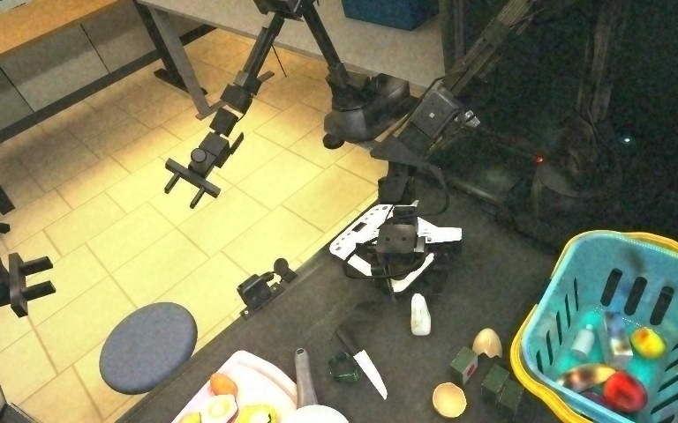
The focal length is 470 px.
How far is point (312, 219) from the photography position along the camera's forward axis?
205.5cm

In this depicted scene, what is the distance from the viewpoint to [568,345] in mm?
661

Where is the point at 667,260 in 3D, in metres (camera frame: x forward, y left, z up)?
(0.594, -0.416, -0.062)

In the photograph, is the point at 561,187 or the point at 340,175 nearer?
the point at 561,187

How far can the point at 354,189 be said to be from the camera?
2.141 meters

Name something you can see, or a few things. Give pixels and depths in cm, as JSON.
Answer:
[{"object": "half egg shell", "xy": [444, 402], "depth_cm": 63.8}, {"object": "toy carton", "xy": [613, 358], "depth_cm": 59.8}, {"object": "green sushi slice", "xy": [464, 358], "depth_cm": 64.1}, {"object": "red toy fruit", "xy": [624, 390], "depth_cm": 56.5}]

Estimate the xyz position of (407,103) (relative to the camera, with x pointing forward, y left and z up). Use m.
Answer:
(1.132, -0.165, 0.261)

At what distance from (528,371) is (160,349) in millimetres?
917

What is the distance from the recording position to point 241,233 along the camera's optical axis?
208.1cm

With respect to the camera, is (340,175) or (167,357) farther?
(340,175)

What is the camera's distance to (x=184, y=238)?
84.09 inches

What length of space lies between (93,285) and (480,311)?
1.840m

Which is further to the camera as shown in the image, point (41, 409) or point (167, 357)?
point (41, 409)

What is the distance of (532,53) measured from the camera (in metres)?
0.844

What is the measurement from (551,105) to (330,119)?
49.6cm

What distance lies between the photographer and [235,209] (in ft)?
7.251

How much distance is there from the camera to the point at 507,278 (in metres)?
0.762

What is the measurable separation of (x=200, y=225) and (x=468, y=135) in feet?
4.872
